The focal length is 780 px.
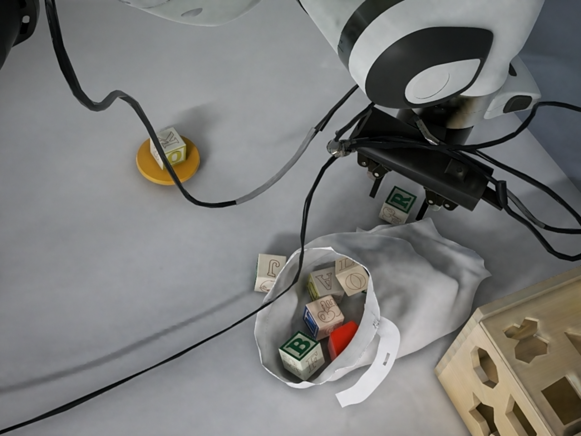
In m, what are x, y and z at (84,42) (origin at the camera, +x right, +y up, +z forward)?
(-0.267, 0.227, 1.007)

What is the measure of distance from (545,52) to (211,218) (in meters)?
0.456

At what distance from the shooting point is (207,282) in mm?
833

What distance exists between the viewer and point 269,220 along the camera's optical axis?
88.9 cm

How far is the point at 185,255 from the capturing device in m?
0.848

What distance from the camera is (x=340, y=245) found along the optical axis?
71.8 cm

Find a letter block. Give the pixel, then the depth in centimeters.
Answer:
(302, 346), 76.6 centimeters

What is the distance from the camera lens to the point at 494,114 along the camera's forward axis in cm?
74.0

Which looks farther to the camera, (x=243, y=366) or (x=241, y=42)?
(x=241, y=42)

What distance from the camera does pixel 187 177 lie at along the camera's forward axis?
2.903 ft

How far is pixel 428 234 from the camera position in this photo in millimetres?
856

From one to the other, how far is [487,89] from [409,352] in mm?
282

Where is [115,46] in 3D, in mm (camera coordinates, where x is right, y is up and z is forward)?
(-228, 223, 1011)

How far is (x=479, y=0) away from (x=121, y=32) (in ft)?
1.866

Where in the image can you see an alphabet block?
(401,206)

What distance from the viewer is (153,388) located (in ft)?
2.491

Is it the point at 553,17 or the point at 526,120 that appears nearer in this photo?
the point at 526,120

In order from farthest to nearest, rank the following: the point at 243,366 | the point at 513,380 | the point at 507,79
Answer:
the point at 243,366, the point at 507,79, the point at 513,380

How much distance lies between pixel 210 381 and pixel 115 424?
0.327 feet
